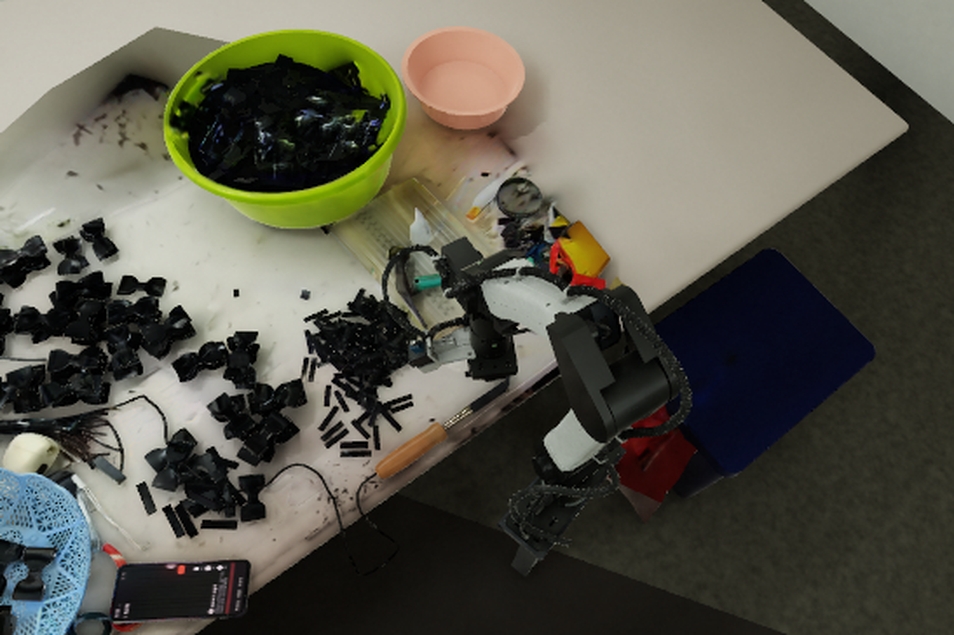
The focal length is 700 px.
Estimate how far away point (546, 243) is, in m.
1.22
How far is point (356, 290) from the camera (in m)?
1.13
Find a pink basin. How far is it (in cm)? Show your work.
Pixel: (456, 91)
Edge pixels: (423, 34), (502, 113)
Size in the image = √((502 − 423)² + (113 − 34)²) = 112 px
Actual size ≈ 21.3 cm
Depth = focal length × actual size / size in the image = 700 × 21.3 / 112 = 133.1 cm
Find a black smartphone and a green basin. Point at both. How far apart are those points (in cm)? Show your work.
Black smartphone: pixel (135, 597), depth ≈ 88.0 cm
Green basin: pixel (346, 189), depth ≈ 104.3 cm
Offset in the image plane ≈ 59.7 cm
Depth offset = 104.3 − 88.0 = 16.3 cm
Total distance = √(offset in the image plane² + depth offset²) = √(59.7² + 16.3²) = 61.9 cm
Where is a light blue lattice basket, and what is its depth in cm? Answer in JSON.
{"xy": [37, 534], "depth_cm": 89.1}
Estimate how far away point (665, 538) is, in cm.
172.5
